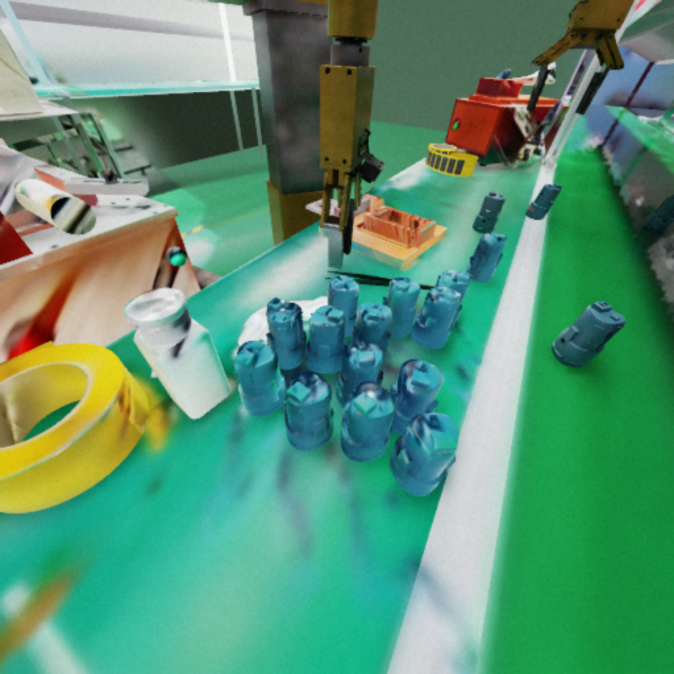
viewer distance to pixel column 315, row 366:
316 mm
the yellow tape roll at column 30, row 482 z-depth:
197 mm
true distance the yellow tape roll at column 30, row 482 to the blue cylinder at column 491, row 199:
758 mm
camera depth of the blue cylinder at column 491, row 199:
578 mm
pixel column 62, row 491 range from camera:
217 mm
pixel column 80, row 338 ↔ pixel column 269, row 37 distance:
653 mm
deeper of pixel column 336, row 271 and pixel column 134, row 320:
pixel column 336, row 271
